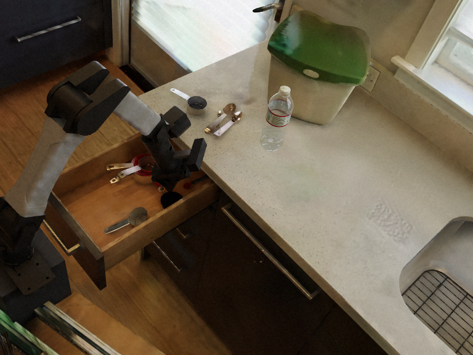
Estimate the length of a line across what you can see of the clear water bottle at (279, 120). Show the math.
Real span ~ 6.1 cm
Edge pixels: (265, 117), (288, 123)
Span in the image = sqrt((288 - 265)**2 + (123 - 117)**2) = 24 px
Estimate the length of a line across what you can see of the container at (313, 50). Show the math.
Real span ~ 28.5 cm
Edge pixels: (297, 118), (330, 21)
Span in the image = sqrt((330 - 297)**2 + (118 - 21)**2) = 102 px
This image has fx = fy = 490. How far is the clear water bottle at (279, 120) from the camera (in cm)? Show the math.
Depth = focal length * real span / span in the image = 490 * 6.1 / 24 = 124.5 cm
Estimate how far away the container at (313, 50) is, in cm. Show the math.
Depth = focal length * real span / span in the image = 490 * 28.5 / 102 = 136.9 cm
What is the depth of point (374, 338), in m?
1.099
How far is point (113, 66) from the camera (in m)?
2.849
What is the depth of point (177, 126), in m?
1.203
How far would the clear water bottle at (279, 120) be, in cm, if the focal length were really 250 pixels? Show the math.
Depth = focal length * real span / span in the image = 250 * 6.1 / 24 = 63.5 cm
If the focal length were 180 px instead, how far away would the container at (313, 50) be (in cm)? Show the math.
Depth = focal length * real span / span in the image = 180 * 28.5 / 102 = 50.3 cm
